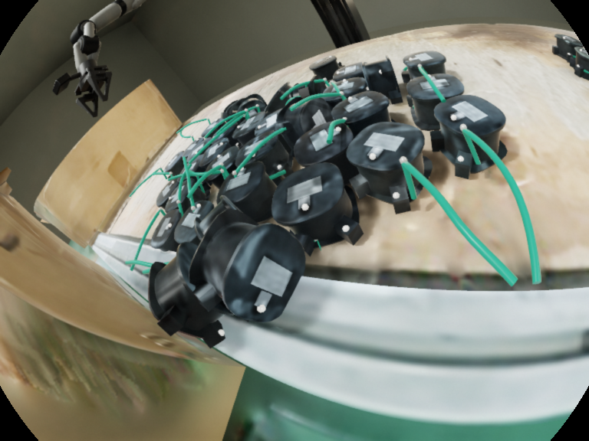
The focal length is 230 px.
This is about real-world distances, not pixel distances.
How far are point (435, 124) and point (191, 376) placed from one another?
17.2cm

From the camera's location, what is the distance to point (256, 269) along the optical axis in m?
0.068

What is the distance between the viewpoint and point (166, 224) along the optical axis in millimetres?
153

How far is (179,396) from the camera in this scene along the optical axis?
64 millimetres

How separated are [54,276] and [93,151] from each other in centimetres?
43.6

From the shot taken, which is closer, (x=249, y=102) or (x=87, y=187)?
(x=249, y=102)

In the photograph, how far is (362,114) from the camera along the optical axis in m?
0.113

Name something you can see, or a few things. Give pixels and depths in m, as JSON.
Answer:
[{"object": "black component", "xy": [169, 280], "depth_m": 0.076}, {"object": "open brown cardboard box", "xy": [126, 135], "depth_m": 0.395}]

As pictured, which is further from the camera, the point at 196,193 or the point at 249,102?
the point at 249,102

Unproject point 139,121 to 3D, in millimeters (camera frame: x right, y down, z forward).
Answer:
(-352, -225, 413)

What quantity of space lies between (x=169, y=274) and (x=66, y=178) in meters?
0.464

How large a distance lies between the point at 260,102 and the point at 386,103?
0.137 meters

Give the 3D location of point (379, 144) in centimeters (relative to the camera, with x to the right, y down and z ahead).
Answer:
(3.7, -3.3, 9.2)

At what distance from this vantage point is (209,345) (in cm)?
8.4

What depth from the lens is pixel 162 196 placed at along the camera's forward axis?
0.197 m

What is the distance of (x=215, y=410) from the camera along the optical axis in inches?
3.04

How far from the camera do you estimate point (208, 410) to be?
7.4cm

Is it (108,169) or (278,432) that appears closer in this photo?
(278,432)
